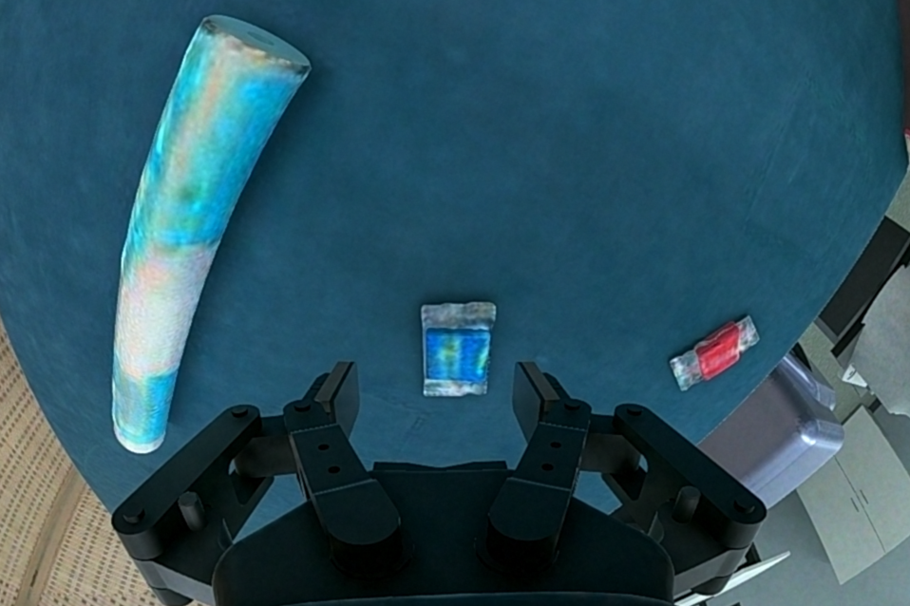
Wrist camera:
- Gripper needs to go left or right to reach the blue wrapped candy at (459, 344)?
- I'd say right.
- Which is nearer the fingertip pads, the red wrapped candy at (702, 357) or pixel (876, 331)?
- That would be the red wrapped candy at (702, 357).
- Which one is less far from the gripper tips: pixel (135, 327) or pixel (197, 260)?
- Pixel (197, 260) is nearest.
- Compute the distance along the gripper's forward axis from the finger tips to the blue wrapped candy at (459, 344). In centimetres, please.
- Around 6 cm to go.
